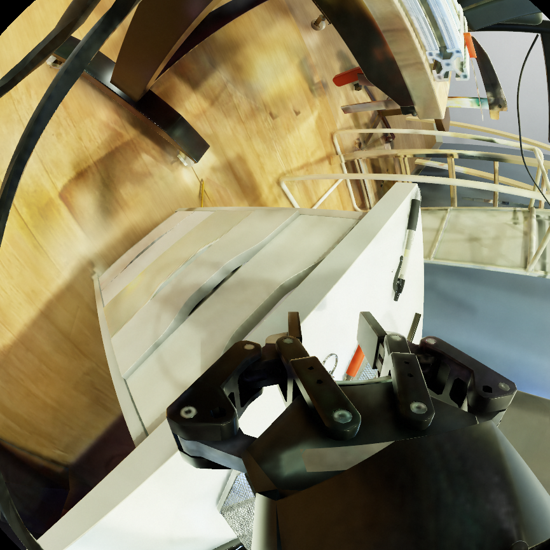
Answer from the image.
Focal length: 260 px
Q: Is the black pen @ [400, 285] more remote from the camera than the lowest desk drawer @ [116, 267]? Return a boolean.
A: false
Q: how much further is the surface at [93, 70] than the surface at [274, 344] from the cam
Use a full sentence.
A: The camera's distance to the surface at [93, 70] is greater than its distance to the surface at [274, 344] by 26 centimetres.
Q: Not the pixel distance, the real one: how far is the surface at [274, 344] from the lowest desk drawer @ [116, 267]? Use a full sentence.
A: As the crow flies, the surface at [274, 344] to the lowest desk drawer @ [116, 267] is 67 centimetres.
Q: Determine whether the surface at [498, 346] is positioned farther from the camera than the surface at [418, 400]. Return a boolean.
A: true
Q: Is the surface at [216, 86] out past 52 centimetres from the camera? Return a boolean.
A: true
